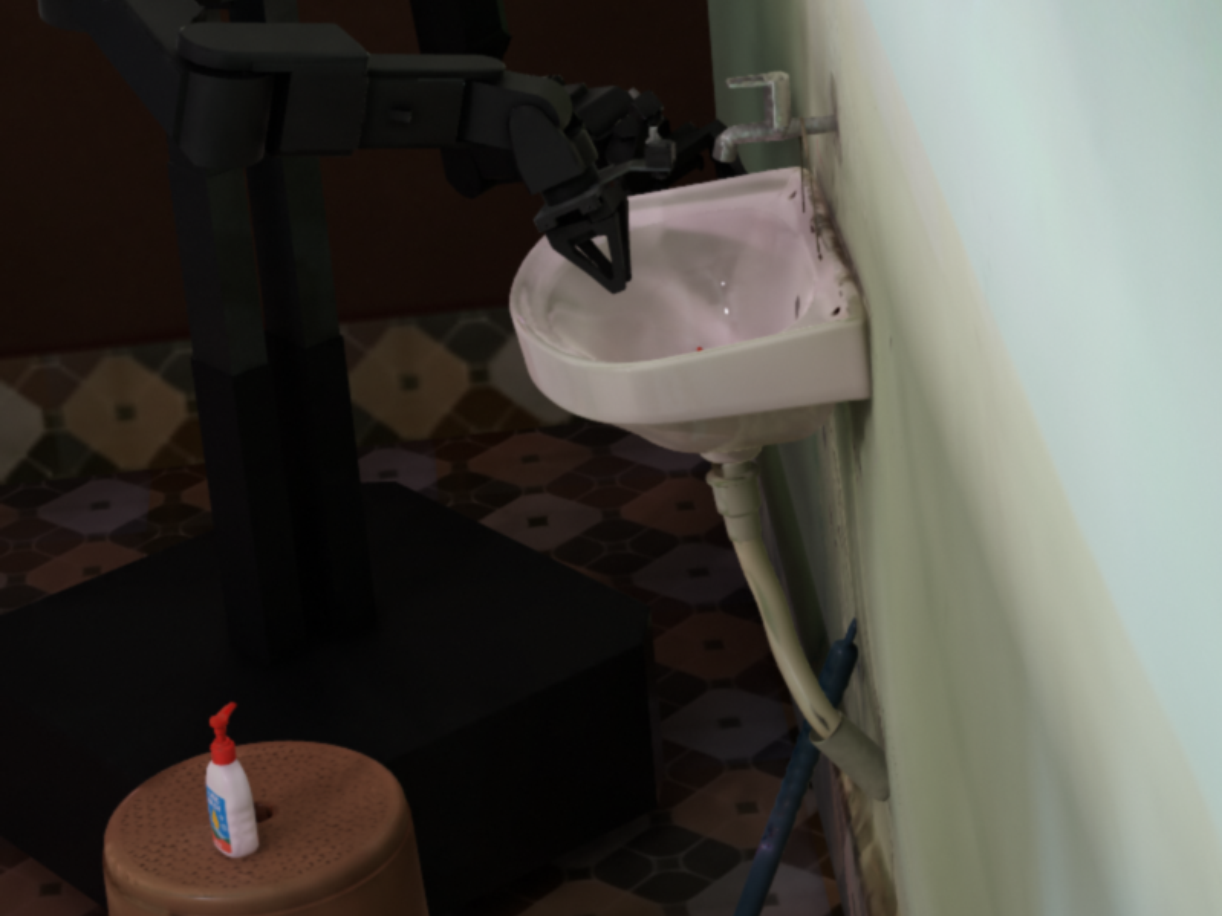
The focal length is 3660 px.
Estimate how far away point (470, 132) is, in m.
3.368
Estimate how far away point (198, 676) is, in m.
3.999
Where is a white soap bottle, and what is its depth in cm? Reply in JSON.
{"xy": [228, 812], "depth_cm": 342.8}
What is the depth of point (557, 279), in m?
3.471
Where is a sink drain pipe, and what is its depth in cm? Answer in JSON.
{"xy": [736, 502], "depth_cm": 344.9}
